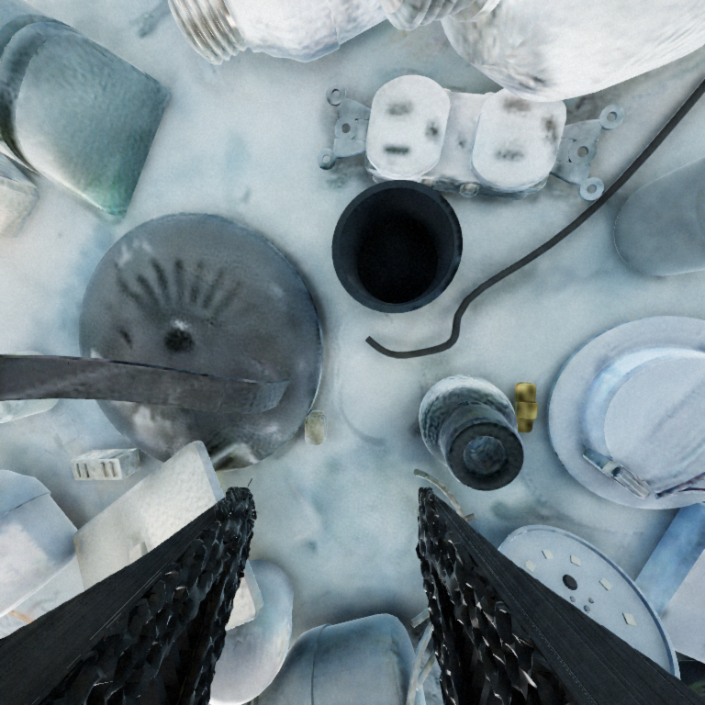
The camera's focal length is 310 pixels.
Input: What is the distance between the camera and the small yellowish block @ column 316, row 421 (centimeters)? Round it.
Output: 14 centimeters
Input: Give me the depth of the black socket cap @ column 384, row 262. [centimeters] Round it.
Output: 12 centimeters
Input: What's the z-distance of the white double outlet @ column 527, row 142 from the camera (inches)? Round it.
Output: 4 inches
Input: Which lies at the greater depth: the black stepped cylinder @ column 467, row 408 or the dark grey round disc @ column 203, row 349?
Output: the dark grey round disc
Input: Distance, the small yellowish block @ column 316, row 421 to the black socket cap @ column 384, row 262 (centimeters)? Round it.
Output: 7 centimeters
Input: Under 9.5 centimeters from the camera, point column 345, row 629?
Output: no
